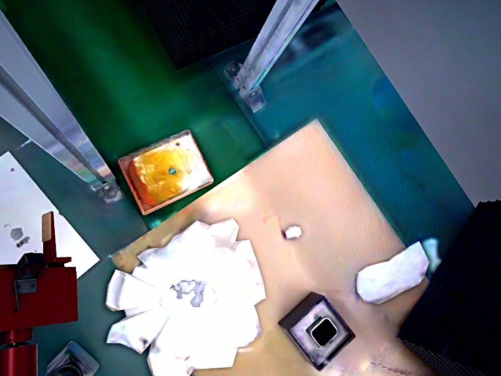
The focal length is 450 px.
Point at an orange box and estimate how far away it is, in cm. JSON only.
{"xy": [195, 165], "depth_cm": 93.6}
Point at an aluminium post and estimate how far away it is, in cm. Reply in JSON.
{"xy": [21, 96], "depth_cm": 34.2}
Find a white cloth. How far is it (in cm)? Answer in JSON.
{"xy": [182, 302], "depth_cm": 83.7}
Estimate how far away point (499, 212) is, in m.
0.990
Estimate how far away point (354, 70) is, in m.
1.058
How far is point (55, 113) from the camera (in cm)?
39.1
